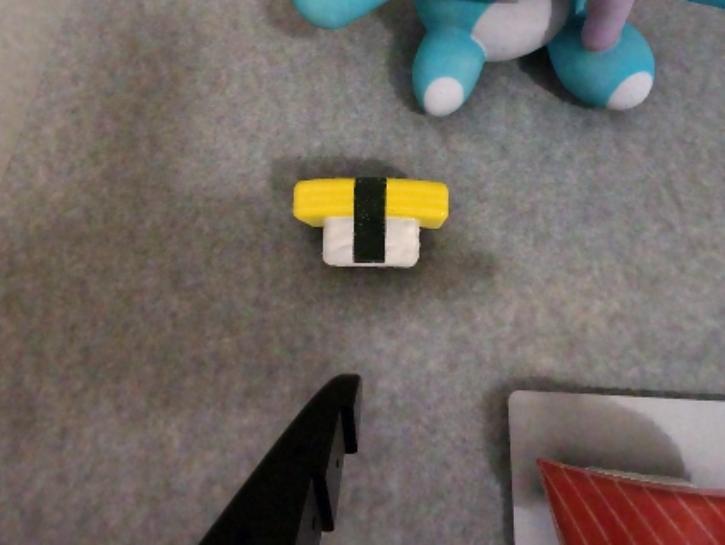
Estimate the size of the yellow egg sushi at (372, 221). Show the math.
Actual span: about 4.0 cm
Opposite edges: (302, 220), (441, 223)
Span in the image = sqrt((441 - 302)^2 + (223 - 220)^2) = 139 px
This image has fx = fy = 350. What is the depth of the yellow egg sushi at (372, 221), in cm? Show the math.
Depth = focal length * actual span / span in the image = 350 * 4.0 / 139 = 10.1 cm
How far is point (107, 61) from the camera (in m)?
0.144
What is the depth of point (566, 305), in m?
0.104
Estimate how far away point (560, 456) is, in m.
0.090
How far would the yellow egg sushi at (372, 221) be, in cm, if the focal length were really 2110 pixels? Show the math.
Depth = focal length * actual span / span in the image = 2110 * 4.0 / 139 = 60.7 cm
